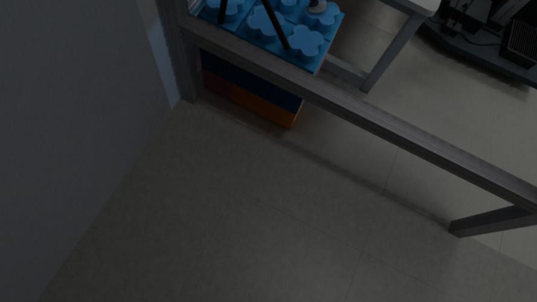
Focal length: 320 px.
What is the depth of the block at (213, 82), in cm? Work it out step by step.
Actual size ≈ 15.1 cm
Endpoints: (202, 78), (233, 91)
Size in pixels = √((233 − 202)² + (91 − 78)²) = 34 px
Distance = focal length × actual size ÷ size in pixels = 320 × 15.1 ÷ 34 = 142.1 cm
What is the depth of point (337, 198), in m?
1.425
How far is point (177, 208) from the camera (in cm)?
130.0
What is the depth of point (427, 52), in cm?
179.7
